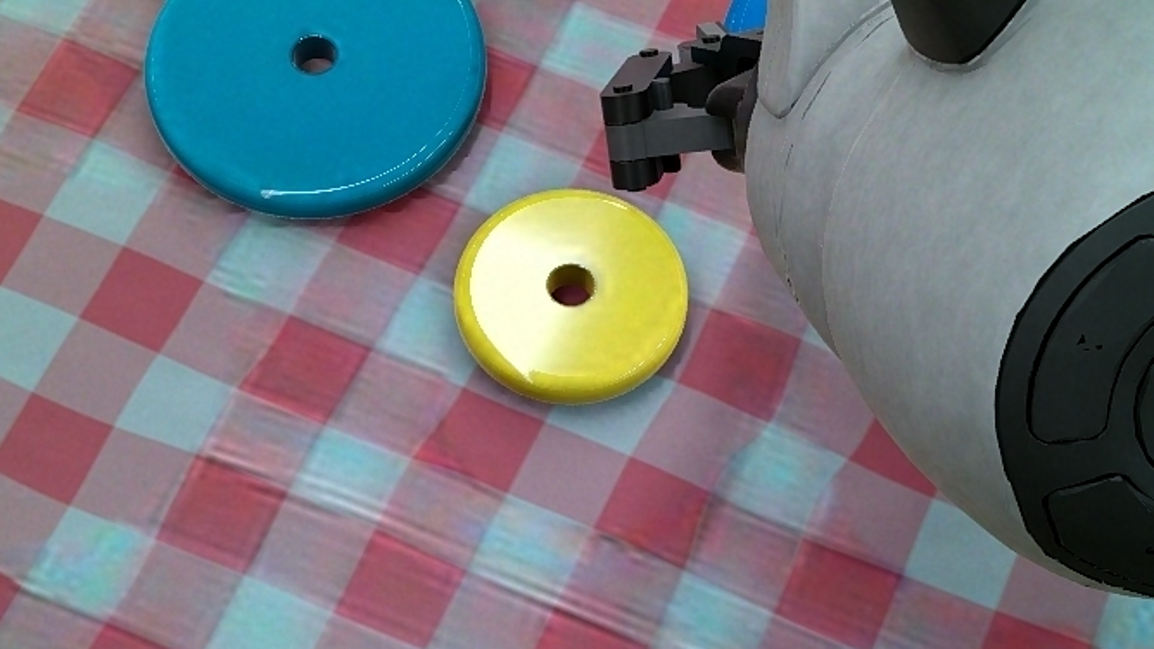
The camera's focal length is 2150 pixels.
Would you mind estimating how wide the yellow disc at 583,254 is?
7.5 cm

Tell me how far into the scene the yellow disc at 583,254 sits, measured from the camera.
70.2 cm

